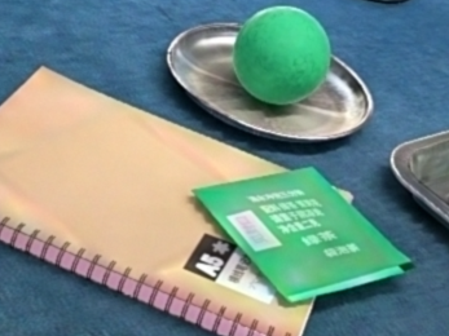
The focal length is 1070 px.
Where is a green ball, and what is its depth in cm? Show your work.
Position in the image: (289, 52)
Opposite edges: (281, 6), (281, 104)
Size in the image = 104 - 6 = 98 px
Real size ≈ 6.2 cm
Distance from the camera = focal length * real size / size in the image = 1070 * 6.2 / 98 = 67.7 cm
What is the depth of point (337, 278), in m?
0.543
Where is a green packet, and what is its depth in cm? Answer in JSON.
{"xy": [312, 250], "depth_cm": 55.2}
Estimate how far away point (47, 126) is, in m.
0.603
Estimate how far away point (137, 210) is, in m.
0.559
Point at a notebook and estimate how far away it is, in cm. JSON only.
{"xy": [66, 186], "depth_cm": 56.1}
